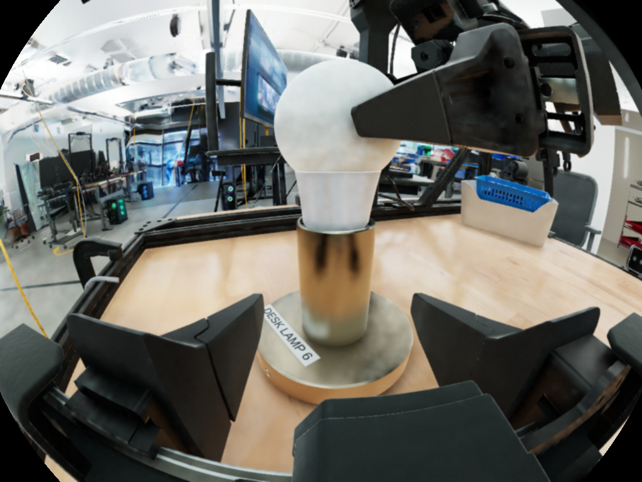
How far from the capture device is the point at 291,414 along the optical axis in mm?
99

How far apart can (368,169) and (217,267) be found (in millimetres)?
210

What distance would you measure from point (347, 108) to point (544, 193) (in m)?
0.518

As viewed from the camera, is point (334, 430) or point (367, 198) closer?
point (334, 430)

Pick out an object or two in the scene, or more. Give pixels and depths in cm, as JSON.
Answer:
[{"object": "plastic bin", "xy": [504, 216], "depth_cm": 33.6}, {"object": "screen", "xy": [264, 97], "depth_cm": 89.5}, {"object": "lamp", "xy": [337, 314], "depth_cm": 11.6}]

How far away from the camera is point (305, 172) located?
99 millimetres

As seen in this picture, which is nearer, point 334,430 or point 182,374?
point 334,430

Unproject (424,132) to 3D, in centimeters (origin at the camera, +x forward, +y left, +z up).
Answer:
(7.5, -3.6, 3.8)

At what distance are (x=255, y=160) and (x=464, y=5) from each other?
2.468ft

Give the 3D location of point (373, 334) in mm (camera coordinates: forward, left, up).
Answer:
(131, -30, -54)

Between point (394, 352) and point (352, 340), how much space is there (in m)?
0.024

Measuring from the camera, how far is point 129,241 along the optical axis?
10.23 inches

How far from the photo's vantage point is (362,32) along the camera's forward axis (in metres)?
0.294

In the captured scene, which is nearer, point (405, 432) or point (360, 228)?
point (405, 432)

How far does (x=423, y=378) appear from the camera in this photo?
117 mm

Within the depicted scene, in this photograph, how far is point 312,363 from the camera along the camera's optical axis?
0.367 ft

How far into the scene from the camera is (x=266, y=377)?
0.397 ft

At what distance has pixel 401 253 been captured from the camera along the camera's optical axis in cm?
28.7
